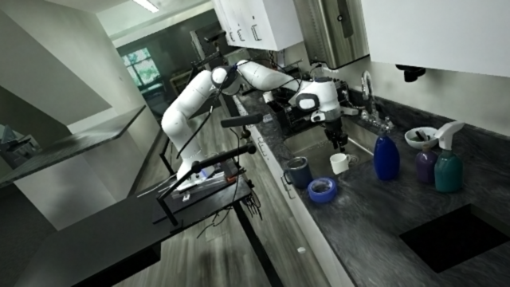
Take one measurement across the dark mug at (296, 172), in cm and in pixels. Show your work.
Actual size ≈ 13.3 cm
Edge pixels: (292, 158), (302, 188)
Apparent size = √((302 − 292)² + (188 − 158)²) = 32 px
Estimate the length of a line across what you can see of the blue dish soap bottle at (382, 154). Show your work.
Actual size ≈ 9.3 cm
Edge pixels: (373, 154), (399, 154)
Apparent size = 399 − 373 = 26 px
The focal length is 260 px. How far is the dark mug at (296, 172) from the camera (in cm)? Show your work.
Distance from the camera = focal length × actual size ÷ apparent size = 260 × 13.3 ÷ 32 = 108.1 cm
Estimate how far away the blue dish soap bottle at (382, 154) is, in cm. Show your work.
Distance from the camera = focal length × actual size ÷ apparent size = 260 × 9.3 ÷ 26 = 93.0 cm
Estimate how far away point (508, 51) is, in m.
0.378
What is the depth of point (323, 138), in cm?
161.7
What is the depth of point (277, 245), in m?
2.008
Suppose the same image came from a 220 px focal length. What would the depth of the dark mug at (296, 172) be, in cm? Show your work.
Distance from the camera = focal length × actual size ÷ apparent size = 220 × 13.3 ÷ 32 = 91.4 cm
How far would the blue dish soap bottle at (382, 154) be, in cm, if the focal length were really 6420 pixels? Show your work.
Distance from the camera = focal length × actual size ÷ apparent size = 6420 × 9.3 ÷ 26 = 2296.4 cm
